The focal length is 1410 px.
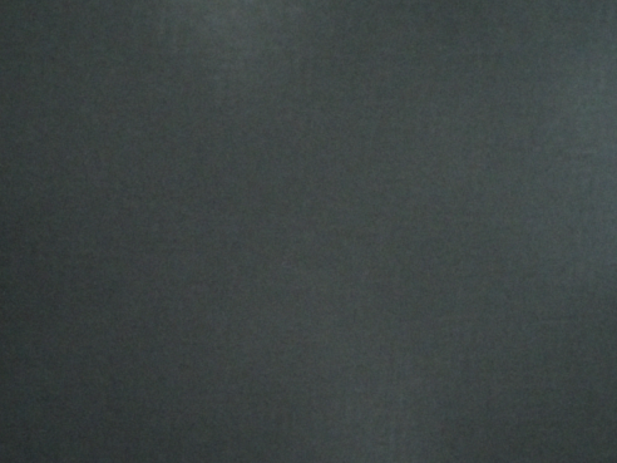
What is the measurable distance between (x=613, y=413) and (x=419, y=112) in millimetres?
31

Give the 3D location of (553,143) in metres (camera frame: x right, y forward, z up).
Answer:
(0.018, 0.103, 0.006)

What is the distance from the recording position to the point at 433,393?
10.8 centimetres

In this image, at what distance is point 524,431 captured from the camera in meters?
0.111

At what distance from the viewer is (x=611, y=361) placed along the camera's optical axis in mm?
111

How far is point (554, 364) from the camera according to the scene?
0.360 ft

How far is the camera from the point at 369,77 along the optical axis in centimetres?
9.7

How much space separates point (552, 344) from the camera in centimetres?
10.9

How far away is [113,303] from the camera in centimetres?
9.9

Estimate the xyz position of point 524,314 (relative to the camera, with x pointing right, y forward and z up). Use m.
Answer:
(0.016, 0.107, -0.006)

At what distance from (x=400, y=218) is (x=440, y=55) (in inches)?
0.48

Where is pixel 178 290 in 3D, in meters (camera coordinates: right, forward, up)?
(-0.009, 0.100, -0.004)

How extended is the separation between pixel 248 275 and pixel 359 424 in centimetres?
1.6

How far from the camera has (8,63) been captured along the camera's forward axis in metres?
0.091

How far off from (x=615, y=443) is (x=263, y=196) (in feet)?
0.121

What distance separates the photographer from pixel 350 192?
0.328 ft
